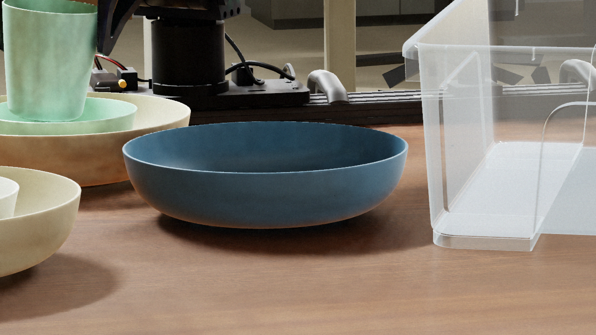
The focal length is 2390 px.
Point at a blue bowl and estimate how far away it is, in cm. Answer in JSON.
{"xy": [231, 190], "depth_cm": 159.1}
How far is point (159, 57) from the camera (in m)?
2.010
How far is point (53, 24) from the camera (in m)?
1.765
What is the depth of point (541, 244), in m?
1.594
